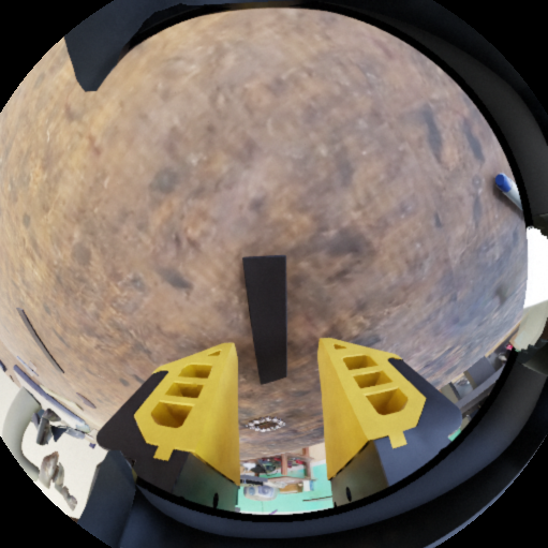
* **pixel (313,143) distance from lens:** 6.2 cm.
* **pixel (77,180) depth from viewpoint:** 6.0 cm.
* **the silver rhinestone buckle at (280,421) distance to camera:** 14.4 cm.
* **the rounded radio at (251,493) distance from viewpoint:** 105.5 cm.
